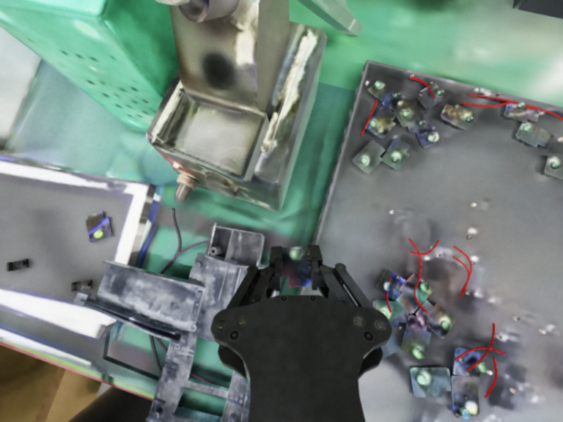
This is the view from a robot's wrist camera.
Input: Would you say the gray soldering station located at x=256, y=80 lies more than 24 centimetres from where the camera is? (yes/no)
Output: No
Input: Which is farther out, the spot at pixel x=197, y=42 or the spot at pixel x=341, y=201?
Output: The spot at pixel x=341, y=201
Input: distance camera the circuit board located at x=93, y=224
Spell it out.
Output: Twenty-three centimetres
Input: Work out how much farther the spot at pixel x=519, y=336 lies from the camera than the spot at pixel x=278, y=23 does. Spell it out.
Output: Seven centimetres
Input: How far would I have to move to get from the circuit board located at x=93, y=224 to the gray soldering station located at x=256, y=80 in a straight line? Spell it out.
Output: Twenty-four centimetres
